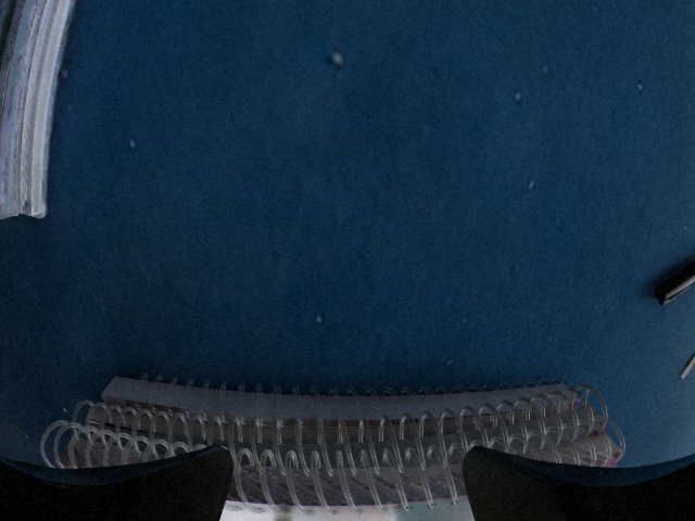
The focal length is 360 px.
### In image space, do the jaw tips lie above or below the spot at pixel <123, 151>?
Below

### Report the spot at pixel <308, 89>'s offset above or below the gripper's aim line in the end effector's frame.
Up: 11.4 cm

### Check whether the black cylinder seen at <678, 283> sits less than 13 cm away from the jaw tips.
Nope

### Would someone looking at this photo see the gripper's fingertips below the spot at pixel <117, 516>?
Nope

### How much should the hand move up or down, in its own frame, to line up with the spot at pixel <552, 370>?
Down: 4.3 cm

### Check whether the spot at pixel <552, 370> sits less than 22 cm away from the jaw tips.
Yep

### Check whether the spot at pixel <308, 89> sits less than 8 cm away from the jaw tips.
Nope

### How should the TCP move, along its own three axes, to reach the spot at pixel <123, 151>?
Left: 10.9 cm, up: 9.3 cm and forward: 8.0 cm

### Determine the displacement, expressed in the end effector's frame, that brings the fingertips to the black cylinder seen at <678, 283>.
Right: 22.6 cm, up: 2.0 cm and forward: 7.7 cm

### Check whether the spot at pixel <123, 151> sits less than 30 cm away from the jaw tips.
Yep

